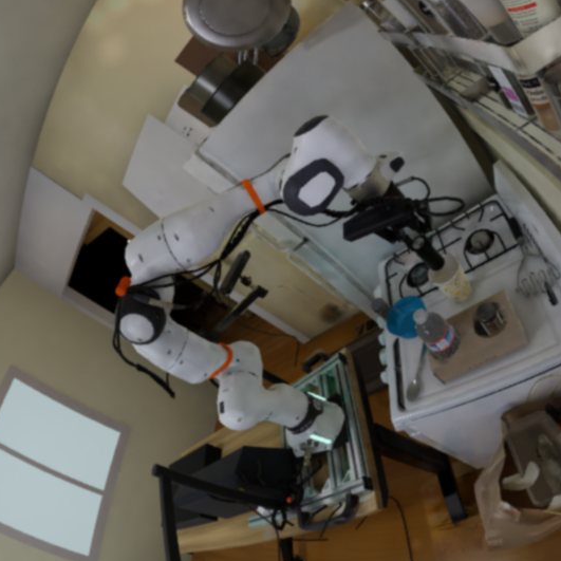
[request] how far away is the hanging pan at (224, 19) from the camera in this shot
Report lengths in centimetres. A rough figure will do.
[reply] 56 cm
[request] depth of the red cap spice bottle at (522, 16)
Report lengths in centimetres. A rough figure will do.
[reply] 13 cm
[request] Identify the one closer to the camera: the clear tub at (544, 477) or the spot at pixel (550, 394).
[reply] the clear tub at (544, 477)
[request] How far back from the lens is the spot at pixel (522, 210)? Report lengths in centimetres. A rough figure will do.
[reply] 70 cm
[request] By how much does the camera's distance to the spot at pixel (410, 292) exceed its distance to the spot at pixel (433, 349)? Report lengths in centimetres. A rough figure will do.
[reply] 39 cm
[request] Where along the depth axis is the spot at pixel (242, 47), counting from the camera? Report lengths in centimetres. A rough figure will do.
[reply] 61 cm
[request] Depth of the spot at pixel (382, 50) from the viewer? Report lengths in centimetres. A rough figure will do.
[reply] 72 cm
